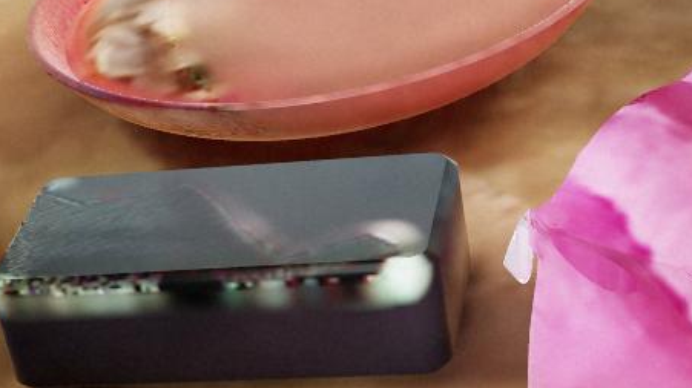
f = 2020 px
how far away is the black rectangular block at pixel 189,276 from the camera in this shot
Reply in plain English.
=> About 461 millimeters from the camera.
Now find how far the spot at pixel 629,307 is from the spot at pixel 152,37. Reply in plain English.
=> Around 226 millimeters.
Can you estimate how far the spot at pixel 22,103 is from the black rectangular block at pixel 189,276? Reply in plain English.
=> My estimate is 194 millimeters.
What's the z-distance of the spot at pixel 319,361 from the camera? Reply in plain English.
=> Roughly 466 millimeters.
